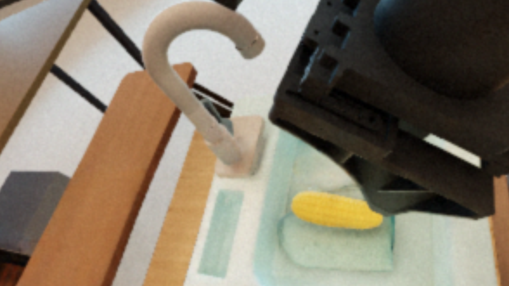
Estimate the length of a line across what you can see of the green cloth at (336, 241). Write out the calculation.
True span ≈ 11.3 cm
Endpoints: (280, 240), (394, 243)
Span in pixels = sqrt((394 - 280)^2 + (243 - 240)^2) = 114 px
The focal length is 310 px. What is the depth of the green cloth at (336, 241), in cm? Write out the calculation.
Distance from the camera = focal length * true span / span in pixels = 310 * 11.3 / 114 = 30.7 cm
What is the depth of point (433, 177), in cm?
12.3
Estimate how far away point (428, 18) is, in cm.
9.6
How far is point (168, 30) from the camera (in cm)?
20.7
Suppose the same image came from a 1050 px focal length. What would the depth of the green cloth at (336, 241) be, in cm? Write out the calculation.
Distance from the camera = focal length * true span / span in pixels = 1050 * 11.3 / 114 = 104.1 cm
